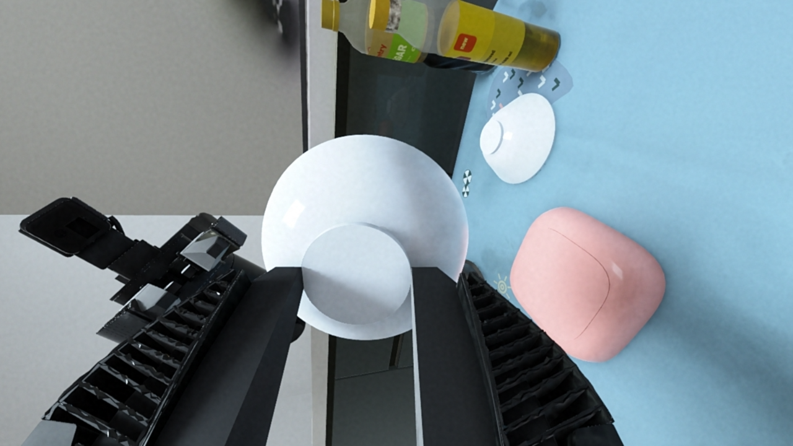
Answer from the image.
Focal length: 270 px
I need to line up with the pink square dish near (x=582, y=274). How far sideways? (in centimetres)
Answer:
17.8cm to the right
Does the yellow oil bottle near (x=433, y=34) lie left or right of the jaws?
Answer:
right
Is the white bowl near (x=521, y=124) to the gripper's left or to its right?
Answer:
right
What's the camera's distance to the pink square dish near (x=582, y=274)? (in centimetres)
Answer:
around 23.5cm
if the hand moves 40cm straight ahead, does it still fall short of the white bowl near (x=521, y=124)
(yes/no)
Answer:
no
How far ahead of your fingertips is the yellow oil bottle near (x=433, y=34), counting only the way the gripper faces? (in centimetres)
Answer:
around 24.1cm
